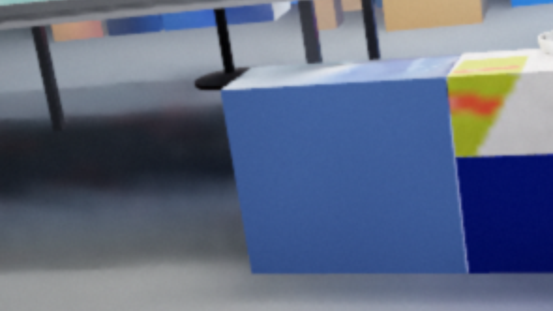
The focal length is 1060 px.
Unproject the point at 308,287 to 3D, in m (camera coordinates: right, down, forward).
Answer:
(0.081, 0.332, 2.691)

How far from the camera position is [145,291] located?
283.5cm

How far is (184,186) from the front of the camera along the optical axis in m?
3.62

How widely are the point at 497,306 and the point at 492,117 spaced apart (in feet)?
1.44

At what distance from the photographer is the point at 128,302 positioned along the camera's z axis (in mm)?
2784

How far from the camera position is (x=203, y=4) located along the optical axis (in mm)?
2879

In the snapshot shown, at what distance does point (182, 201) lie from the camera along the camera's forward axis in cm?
347.3

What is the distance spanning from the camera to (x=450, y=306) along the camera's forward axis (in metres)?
2.46

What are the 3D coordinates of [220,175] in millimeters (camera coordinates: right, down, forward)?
(-191, 67, 3673)

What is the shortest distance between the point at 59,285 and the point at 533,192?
1.32m

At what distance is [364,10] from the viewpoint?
4069 mm

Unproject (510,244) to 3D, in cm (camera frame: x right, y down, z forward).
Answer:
(56.7, 21.6, 255.3)

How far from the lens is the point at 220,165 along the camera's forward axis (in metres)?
3.77

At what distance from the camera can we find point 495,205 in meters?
2.53

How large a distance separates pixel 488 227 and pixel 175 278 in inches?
33.91

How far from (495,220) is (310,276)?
1.681 ft

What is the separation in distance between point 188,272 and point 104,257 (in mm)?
329
